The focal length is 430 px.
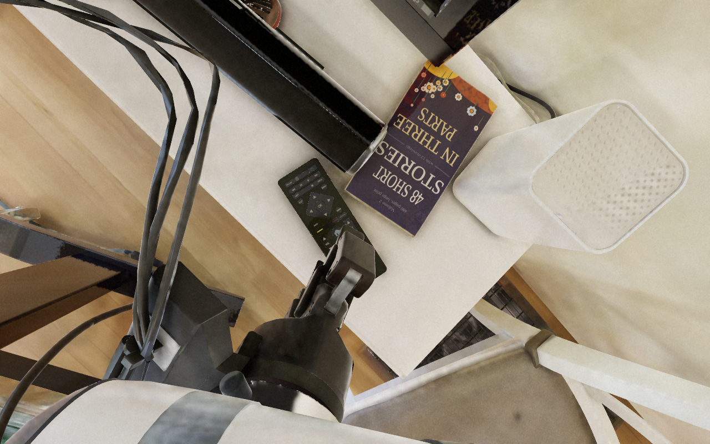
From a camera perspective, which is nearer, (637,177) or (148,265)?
(148,265)

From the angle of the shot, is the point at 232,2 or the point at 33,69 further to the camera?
the point at 33,69

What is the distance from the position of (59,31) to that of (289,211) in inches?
12.56

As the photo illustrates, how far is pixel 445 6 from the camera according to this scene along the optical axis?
1.281 ft

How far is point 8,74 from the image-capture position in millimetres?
1028

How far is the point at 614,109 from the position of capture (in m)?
0.354

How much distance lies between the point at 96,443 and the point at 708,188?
23.23 inches

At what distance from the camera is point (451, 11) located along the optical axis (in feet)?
1.281

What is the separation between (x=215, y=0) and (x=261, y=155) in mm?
168

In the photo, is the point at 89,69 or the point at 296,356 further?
the point at 89,69

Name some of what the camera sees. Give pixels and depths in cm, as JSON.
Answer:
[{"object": "black soundbar", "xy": [223, 26], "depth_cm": 42.2}, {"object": "white chair", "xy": [653, 386], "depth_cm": 55.9}, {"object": "dark purple paperback", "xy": [430, 150], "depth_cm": 51.7}, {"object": "white router", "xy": [553, 167], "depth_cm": 36.7}]

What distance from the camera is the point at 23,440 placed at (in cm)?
10.7

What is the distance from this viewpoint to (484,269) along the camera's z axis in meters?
0.566

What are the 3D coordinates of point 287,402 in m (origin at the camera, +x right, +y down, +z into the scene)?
(-0.035, 0.092, 0.222)

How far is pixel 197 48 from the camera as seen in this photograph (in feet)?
1.469

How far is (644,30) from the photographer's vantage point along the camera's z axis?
0.398 meters

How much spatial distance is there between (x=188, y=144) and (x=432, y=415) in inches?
25.38

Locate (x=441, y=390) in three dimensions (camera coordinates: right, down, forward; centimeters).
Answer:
(14.3, 28.1, 72.1)
